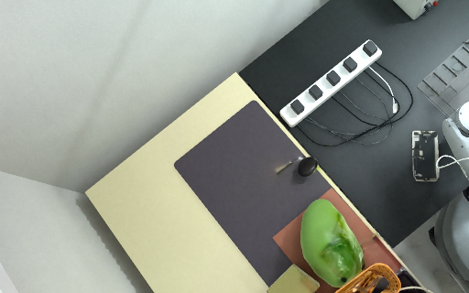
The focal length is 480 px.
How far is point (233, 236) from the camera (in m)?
1.29
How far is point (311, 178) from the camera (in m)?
1.30
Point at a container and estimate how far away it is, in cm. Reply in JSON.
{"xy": [367, 279], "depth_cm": 116.0}
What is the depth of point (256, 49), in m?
1.53
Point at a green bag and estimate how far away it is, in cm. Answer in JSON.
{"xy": [325, 245], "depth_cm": 113.3}
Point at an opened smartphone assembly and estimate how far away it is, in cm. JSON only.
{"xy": [425, 170], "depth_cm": 127.9}
